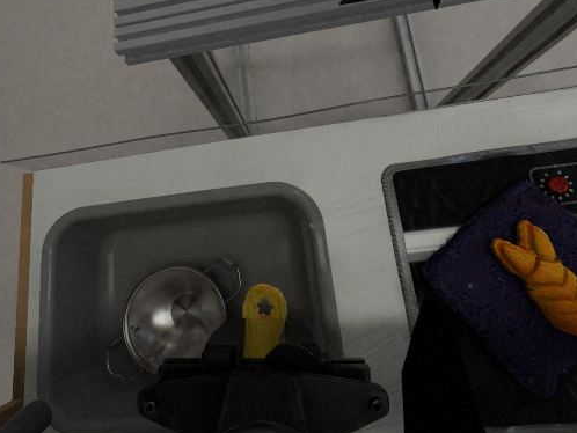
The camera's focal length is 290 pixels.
Taken left-right from the claw, the silver dish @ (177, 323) is located 3 in to the left.
The side-to-side move that centers the gripper on the purple cloth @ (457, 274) is 5 in to the right.
Ignoring sideways offset, the silver dish is ahead of the fingertips along the gripper's axis by 4 in.
